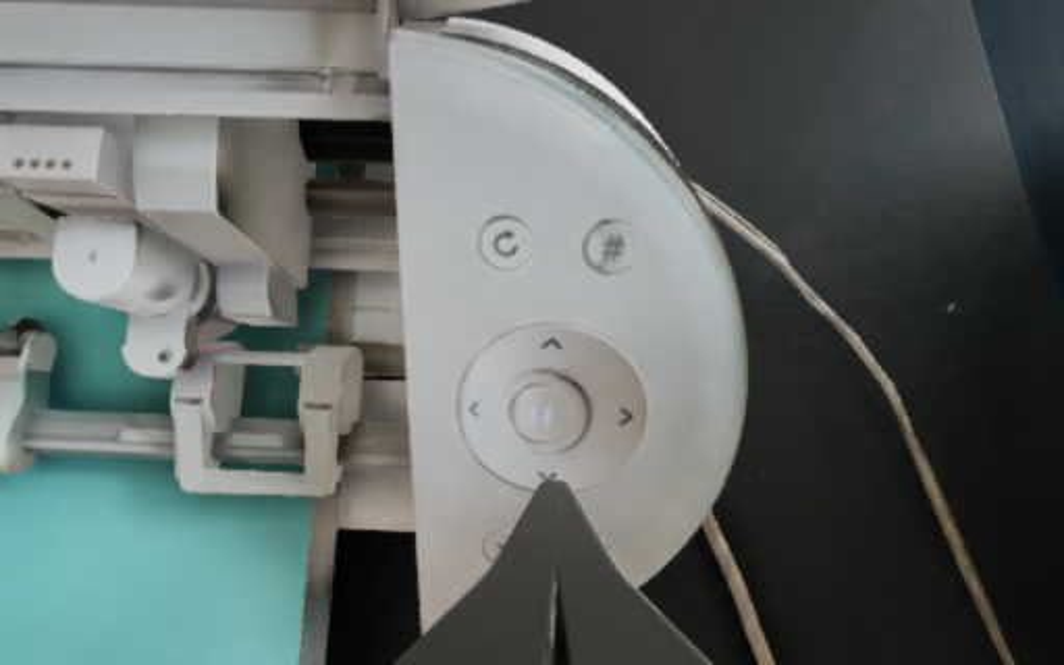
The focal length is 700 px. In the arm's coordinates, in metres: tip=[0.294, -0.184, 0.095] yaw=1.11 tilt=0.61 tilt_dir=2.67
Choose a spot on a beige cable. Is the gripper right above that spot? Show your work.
Beige cable: pixel (709, 530)
Spot straight below the gripper: (552, 489)
Error right in the image ~ 0.047 m
Error up in the image ~ -0.017 m
Image right, in the arm's axes = (cos(yaw), sin(yaw)) = (cos(1.11), sin(1.11)) = (0.445, 0.896)
Image up, in the arm's axes = (-sin(yaw), cos(yaw)) = (-0.896, 0.445)
Move = error right * image right + error up * image up = 0.047 * (0.445, 0.896) + (-0.017) * (-0.896, 0.445) = (0.036, 0.035) m
Target = tip + move = (0.294, -0.184) + (0.036, 0.035) = (0.330, -0.149) m
Length of the move = sqrt(0.036**2 + 0.035**2) = 0.050 m
Lined up (within 0.02 m)? 0.050 >= 0.02, so no
